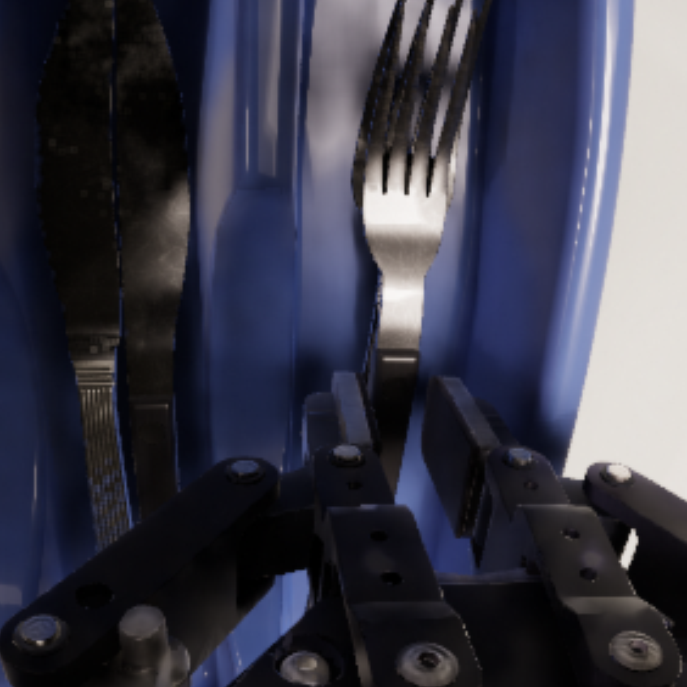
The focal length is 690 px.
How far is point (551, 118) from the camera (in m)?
0.13
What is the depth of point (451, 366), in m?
0.19
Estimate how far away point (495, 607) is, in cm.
8.5
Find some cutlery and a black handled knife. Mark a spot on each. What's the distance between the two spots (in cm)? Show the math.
Cutlery: at (393, 383), depth ≈ 17.0 cm
Black handled knife: at (144, 210), depth ≈ 16.1 cm
Gap in the image plane ≈ 7.4 cm
Depth gap = 17.0 - 16.1 = 0.9 cm
Distance = √(gap in the image plane² + depth gap²) = √(7.4² + 0.9²) = 7.5 cm
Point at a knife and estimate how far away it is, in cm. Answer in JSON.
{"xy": [76, 188], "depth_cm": 15.6}
